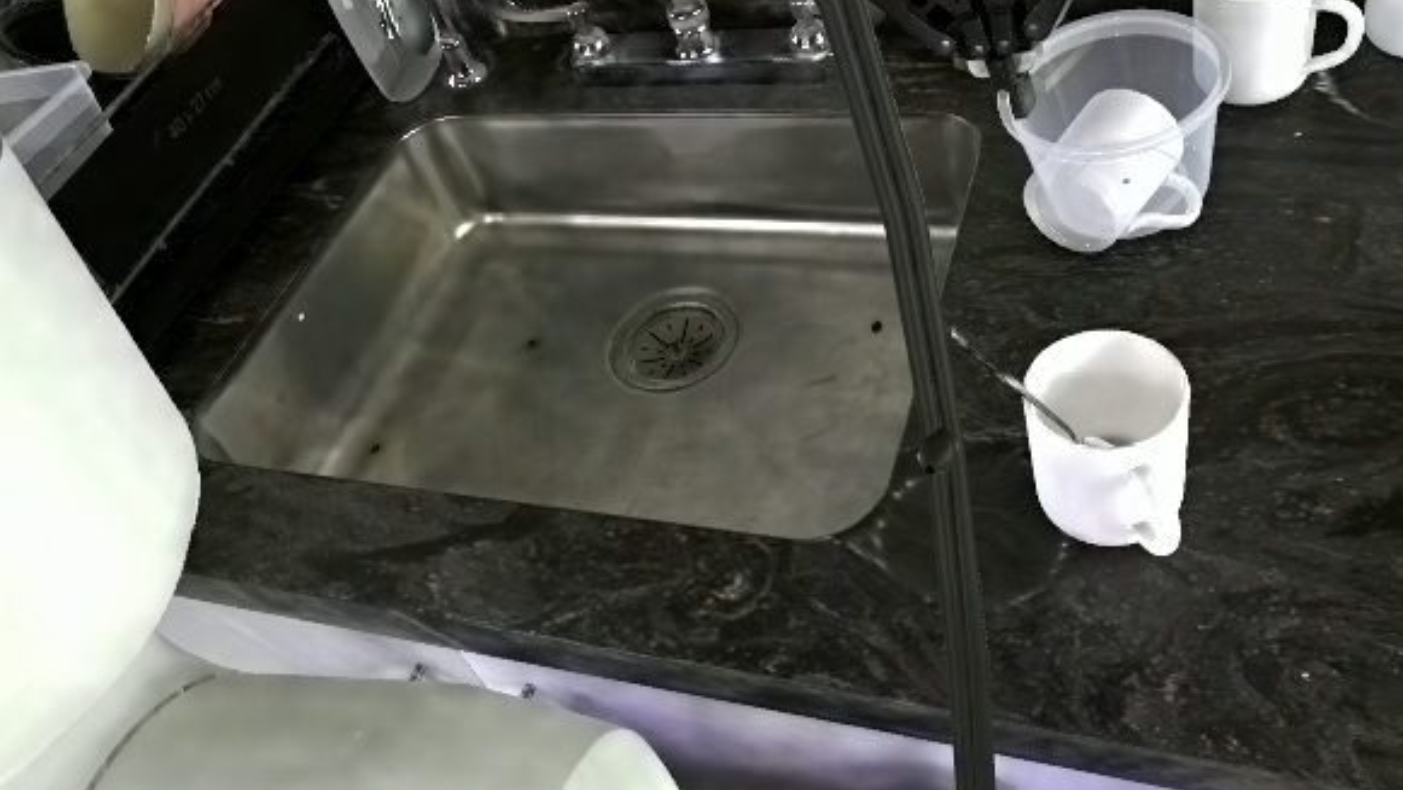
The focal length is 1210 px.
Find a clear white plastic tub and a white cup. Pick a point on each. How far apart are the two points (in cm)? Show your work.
Clear white plastic tub: pixel (1160, 95), depth ≈ 68.6 cm
White cup: pixel (1114, 390), depth ≈ 64.8 cm
Offset in the image plane ≈ 16.9 cm
Depth offset = 68.6 − 64.8 = 3.8 cm
Straight-line distance = √(offset in the image plane² + depth offset²) = √(16.9² + 3.8²) = 17.3 cm
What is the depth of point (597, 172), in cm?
109.0
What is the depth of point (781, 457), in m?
0.91
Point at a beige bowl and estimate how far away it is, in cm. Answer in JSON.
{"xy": [124, 32], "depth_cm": 104.9}
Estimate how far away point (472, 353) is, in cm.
107.5
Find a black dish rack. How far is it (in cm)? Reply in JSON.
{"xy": [247, 90], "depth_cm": 101.6}
